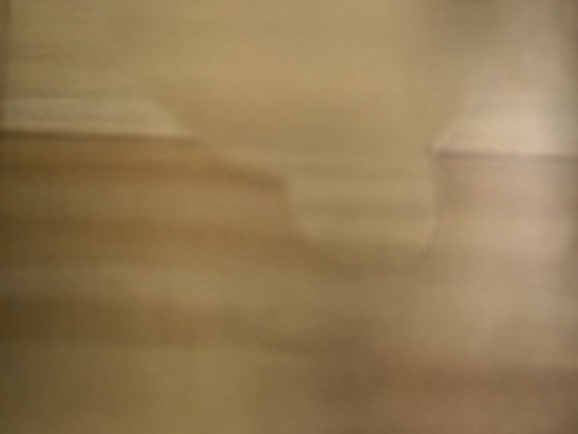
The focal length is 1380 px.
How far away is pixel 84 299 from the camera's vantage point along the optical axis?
38.5 centimetres

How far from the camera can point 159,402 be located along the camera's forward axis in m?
0.385

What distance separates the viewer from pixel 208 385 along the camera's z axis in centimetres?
38.4

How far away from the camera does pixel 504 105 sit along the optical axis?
37.4 cm

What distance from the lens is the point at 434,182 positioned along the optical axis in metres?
0.376

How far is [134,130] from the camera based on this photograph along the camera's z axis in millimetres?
383

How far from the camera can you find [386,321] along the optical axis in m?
0.379

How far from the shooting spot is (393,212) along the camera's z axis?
1.239 feet

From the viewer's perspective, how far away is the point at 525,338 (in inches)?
14.80

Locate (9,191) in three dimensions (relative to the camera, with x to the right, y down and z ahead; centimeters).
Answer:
(-7.6, -0.7, 38.6)

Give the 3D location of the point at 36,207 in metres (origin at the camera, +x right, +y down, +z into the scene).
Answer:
(-0.068, -0.003, 0.386)

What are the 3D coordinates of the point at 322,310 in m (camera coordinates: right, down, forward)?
(0.009, 0.025, 0.380)
